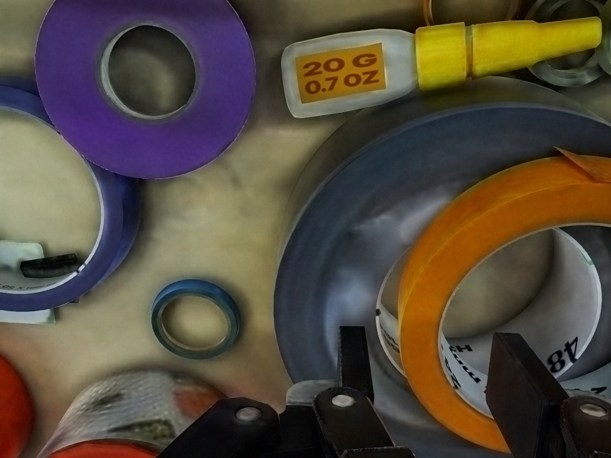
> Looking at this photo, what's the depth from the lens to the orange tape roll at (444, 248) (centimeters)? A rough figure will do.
around 18 centimeters
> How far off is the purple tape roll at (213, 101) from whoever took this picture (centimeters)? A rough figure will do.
around 21 centimeters
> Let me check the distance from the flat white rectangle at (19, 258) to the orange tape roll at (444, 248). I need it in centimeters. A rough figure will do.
around 18 centimeters
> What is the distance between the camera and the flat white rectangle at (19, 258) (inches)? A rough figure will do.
around 10 inches
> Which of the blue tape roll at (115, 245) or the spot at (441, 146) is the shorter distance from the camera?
the spot at (441, 146)
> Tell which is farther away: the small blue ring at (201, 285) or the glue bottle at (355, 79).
the small blue ring
